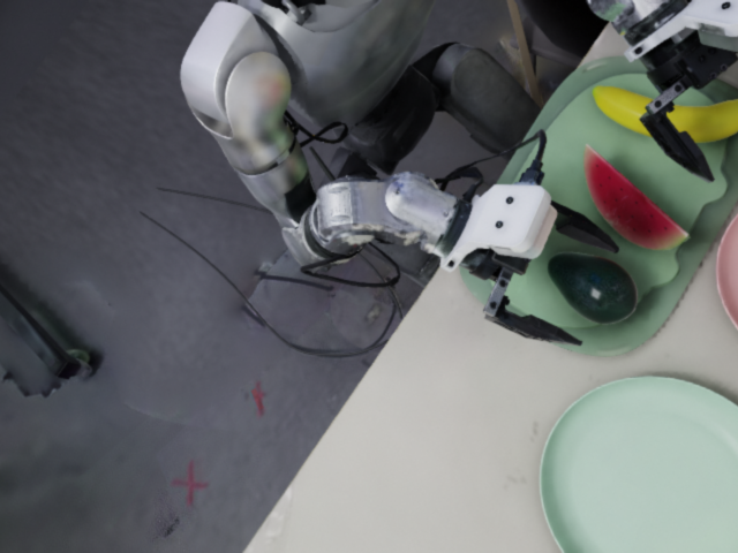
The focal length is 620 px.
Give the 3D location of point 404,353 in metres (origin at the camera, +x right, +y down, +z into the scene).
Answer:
(0.037, 0.082, 0.665)

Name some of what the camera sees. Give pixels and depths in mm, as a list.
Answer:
- dark green avocado (586, 293): 566 mm
- red watermelon slice (661, 234): 569 mm

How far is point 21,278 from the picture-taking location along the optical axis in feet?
6.497

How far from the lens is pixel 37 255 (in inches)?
78.37

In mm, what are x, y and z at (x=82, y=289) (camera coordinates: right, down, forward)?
(-888, 41, 1875)

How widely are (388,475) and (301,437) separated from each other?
0.897 metres

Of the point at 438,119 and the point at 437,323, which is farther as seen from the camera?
the point at 438,119

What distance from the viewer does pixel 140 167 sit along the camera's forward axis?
1966mm

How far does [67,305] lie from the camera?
73.76 inches

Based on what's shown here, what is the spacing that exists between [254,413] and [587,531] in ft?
3.650

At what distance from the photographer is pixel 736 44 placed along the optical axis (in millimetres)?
446

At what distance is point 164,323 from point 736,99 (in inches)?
58.69

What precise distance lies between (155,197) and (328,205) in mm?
1549

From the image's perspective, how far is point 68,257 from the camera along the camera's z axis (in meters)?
1.940

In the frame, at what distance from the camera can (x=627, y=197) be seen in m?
0.588

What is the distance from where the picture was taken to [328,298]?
1.586 metres

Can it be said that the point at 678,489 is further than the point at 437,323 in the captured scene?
No

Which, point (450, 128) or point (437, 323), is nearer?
point (437, 323)
